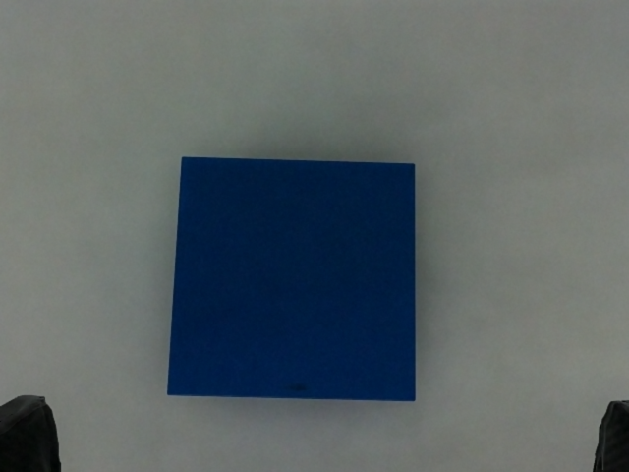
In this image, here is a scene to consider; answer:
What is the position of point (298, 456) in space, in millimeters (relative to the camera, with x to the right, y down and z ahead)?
(-4, 59, 185)

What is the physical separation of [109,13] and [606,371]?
0.176 metres

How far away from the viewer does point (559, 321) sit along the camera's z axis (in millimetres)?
193

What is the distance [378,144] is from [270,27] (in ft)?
0.158

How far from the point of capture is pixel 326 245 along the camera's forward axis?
0.145 meters

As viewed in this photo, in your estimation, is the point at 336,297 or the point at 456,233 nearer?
the point at 336,297

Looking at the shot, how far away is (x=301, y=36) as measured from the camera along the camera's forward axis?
20.7cm

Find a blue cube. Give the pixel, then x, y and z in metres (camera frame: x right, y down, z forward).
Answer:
[291, 234], at (-0.005, 0.000, 0.145)

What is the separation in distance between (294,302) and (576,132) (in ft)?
0.362

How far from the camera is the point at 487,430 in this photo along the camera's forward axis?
0.188 metres

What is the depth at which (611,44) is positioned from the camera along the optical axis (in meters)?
0.208

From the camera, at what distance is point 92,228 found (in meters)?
0.195

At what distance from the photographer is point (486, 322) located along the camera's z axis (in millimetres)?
193

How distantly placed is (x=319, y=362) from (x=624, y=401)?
5.7 cm

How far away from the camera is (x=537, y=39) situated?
208mm

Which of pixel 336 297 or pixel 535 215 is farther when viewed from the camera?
pixel 535 215

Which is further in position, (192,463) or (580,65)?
(580,65)

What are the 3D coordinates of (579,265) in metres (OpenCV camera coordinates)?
(0.075, 0.008, 0.196)
